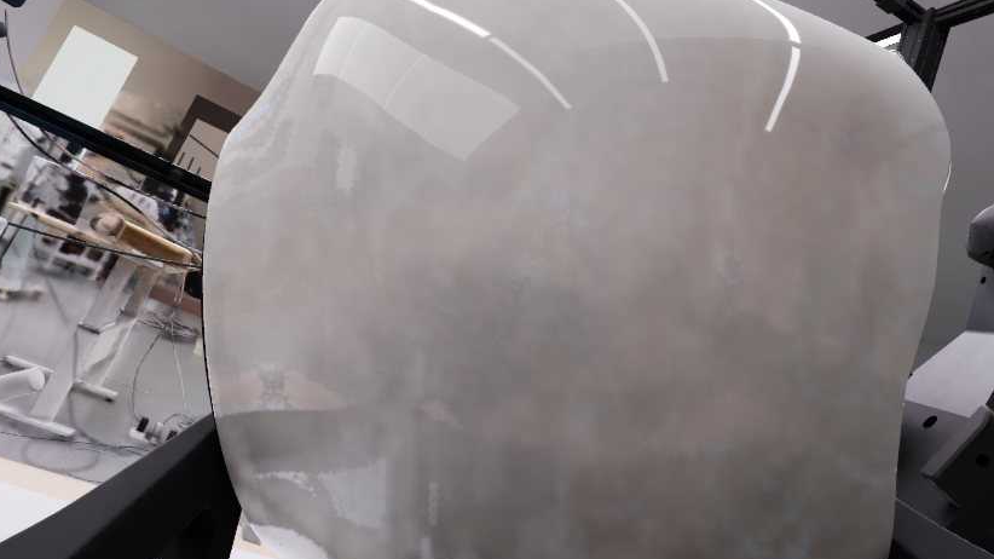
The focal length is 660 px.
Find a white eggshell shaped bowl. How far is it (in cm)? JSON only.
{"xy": [457, 379], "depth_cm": 6.0}
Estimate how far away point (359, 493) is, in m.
0.066
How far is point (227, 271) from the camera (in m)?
0.085
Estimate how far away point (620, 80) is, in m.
0.065
